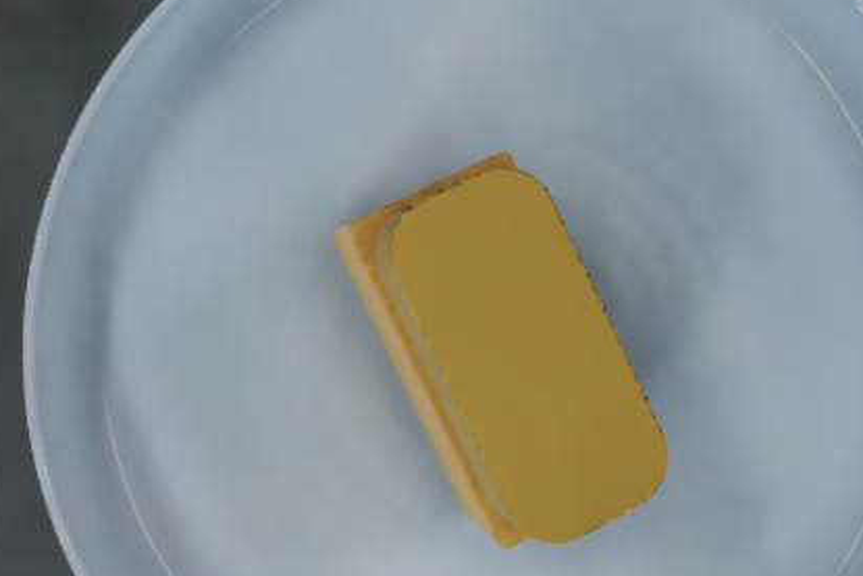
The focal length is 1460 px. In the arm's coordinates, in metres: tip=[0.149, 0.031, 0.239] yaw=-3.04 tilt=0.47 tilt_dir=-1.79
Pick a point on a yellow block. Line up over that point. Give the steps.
Yellow block: at (535, 402)
Where the gripper would land: (359, 378)
Gap right in the picture ≈ 0.023 m
Gap up in the picture ≈ 0.000 m
Picture right, in the arm's axes = (cos(yaw), sin(yaw)) = (cos(-3.04), sin(-3.04)) = (-0.995, -0.101)
Picture up, in the arm's axes = (-sin(yaw), cos(yaw)) = (0.101, -0.995)
Move = gap right × picture right + gap up × picture up = 0.023 × (-0.995, -0.101) + 0.000 × (0.101, -0.995) = (-0.023, -0.002) m
New position = tip + move = (0.149, 0.031) + (-0.023, -0.002) = (0.126, 0.029) m
Length of the move = √((-0.023)² + (-0.002)²) = 0.023 m
Lined up before the move (within 0.02 m)? 0.023 ≥ 0.02, so no
